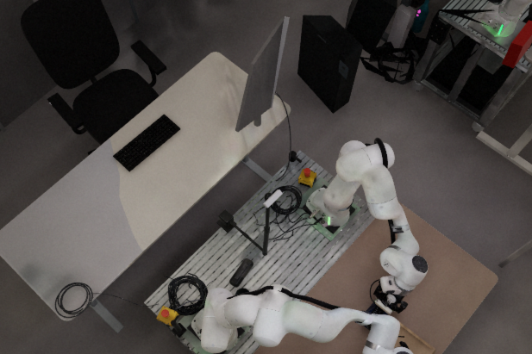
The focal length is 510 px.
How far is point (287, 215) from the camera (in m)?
2.538
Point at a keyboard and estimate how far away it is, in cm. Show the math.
Position in the image: (152, 139)
Edges: (120, 164), (172, 121)
Size in pixels = √((172 - 120)² + (164 - 121)²) = 67 px
True size ≈ 35.8 cm
Depth = focal length × true size / size in pixels = 510 × 35.8 / 67 = 272.5 cm
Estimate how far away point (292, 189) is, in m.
2.605
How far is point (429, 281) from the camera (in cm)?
230.7
